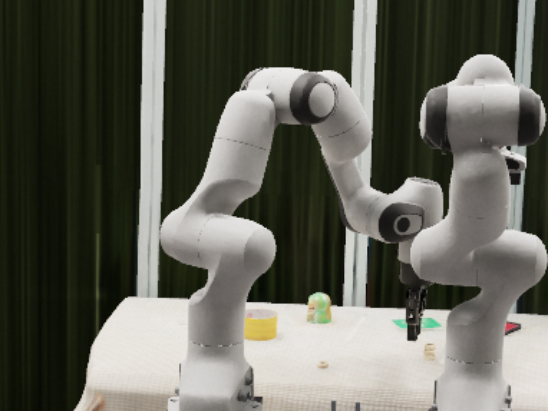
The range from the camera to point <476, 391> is 3.41m.
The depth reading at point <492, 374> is 3.44m.
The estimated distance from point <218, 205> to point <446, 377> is 0.55m.
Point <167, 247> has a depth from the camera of 3.53m.
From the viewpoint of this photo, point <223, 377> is 3.48m away.
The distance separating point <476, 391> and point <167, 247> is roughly 0.66m.
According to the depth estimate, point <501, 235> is 3.40m from the camera.
